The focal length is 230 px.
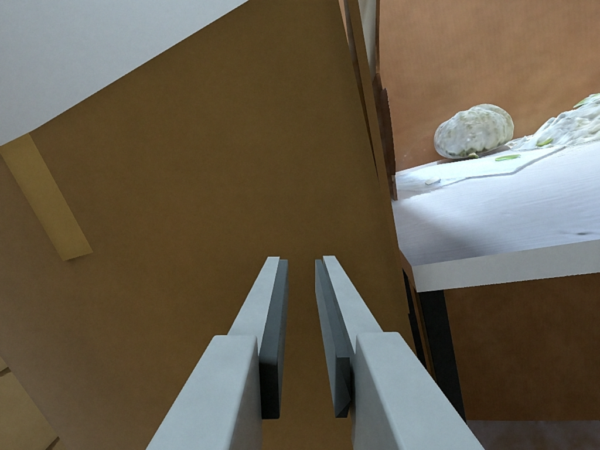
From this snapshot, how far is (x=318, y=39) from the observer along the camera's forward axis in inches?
3.98

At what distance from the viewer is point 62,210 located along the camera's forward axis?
171mm

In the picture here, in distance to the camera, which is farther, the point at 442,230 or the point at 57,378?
the point at 57,378

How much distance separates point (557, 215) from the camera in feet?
0.474

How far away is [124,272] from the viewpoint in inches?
6.92

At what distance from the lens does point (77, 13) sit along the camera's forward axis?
0.689 metres

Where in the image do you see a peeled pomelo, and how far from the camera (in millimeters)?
(497, 126), 394 millimeters

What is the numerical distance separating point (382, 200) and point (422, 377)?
0.096m

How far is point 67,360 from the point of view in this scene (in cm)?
23.6

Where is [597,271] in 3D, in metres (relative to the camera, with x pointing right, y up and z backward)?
(0.150, -0.023, -0.116)

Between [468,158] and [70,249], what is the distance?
58.3cm

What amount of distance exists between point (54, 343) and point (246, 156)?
0.288 meters

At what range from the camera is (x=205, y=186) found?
0.137m

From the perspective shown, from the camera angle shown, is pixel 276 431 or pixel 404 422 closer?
pixel 404 422

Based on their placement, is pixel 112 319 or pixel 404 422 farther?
pixel 112 319

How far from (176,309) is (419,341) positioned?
0.612 m

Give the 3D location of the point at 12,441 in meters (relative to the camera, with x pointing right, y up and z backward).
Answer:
(-0.851, -0.640, -0.682)

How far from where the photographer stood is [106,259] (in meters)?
0.176
